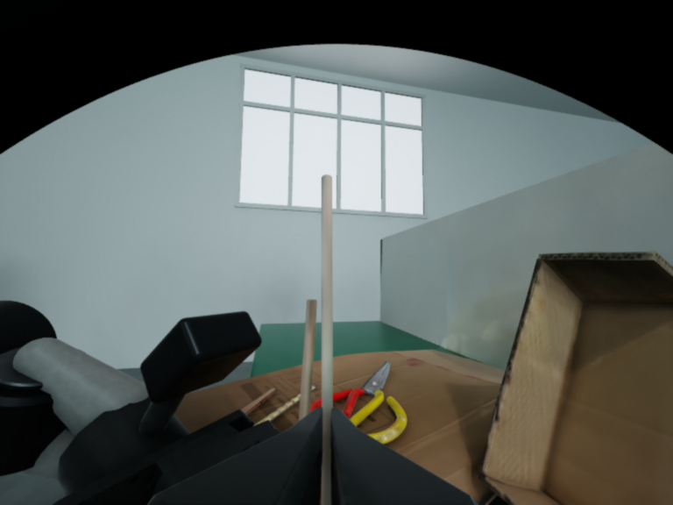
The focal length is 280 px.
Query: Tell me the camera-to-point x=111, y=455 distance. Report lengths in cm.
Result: 14.6 centimeters
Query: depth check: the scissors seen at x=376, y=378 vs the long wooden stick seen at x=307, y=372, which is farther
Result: the scissors
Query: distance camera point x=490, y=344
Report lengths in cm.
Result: 71.2 centimeters
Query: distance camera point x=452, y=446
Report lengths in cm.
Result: 28.7 centimeters
